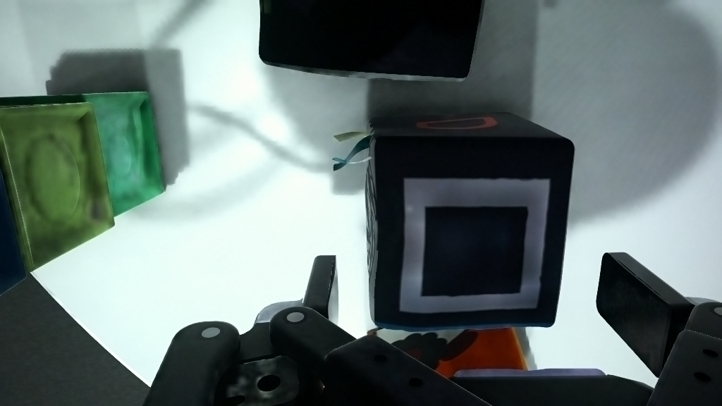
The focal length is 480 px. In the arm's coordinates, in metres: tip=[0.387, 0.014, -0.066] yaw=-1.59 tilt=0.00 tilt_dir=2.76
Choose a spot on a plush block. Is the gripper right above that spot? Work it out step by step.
Plush block: pixel (482, 210)
Spot straight below the gripper: (454, 246)
Error right in the picture ≈ 0.010 m
Error up in the picture ≈ 0.014 m
Picture right, in the arm's axes = (cos(yaw), sin(yaw)) = (cos(-1.59), sin(-1.59)) = (-0.019, -1.000)
Picture up, in the arm's axes = (-sin(yaw), cos(yaw)) = (1.000, -0.019)
Move = error right * picture right + error up * picture up = 0.010 * (-0.019, -1.000) + 0.014 * (1.000, -0.019) = (0.014, -0.010) m
Goal = tip + move = (0.387, 0.014) + (0.014, -0.010) = (0.401, 0.004) m
Length of the move = sqrt(0.014^2 + (-0.010)^2) = 0.017 m
Lined up (within 0.02 m)? 0.017 < 0.02, so yes
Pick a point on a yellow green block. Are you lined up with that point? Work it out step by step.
Yellow green block: pixel (58, 196)
Spot straight below the gripper: (454, 246)
Error right in the picture ≈ -0.146 m
Error up in the picture ≈ 0.022 m
Picture right, in the arm's axes = (cos(yaw), sin(yaw)) = (cos(-1.59), sin(-1.59)) = (-0.019, -1.000)
Picture up, in the arm's axes = (-sin(yaw), cos(yaw)) = (1.000, -0.019)
Move = error right * picture right + error up * picture up = -0.146 * (-0.019, -1.000) + 0.022 * (1.000, -0.019) = (0.025, 0.146) m
Goal = tip + move = (0.387, 0.014) + (0.025, 0.146) = (0.412, 0.160) m
Length of the move = sqrt(0.025^2 + 0.146^2) = 0.148 m
Lined up (within 0.02 m)? 0.148 >= 0.02, so no
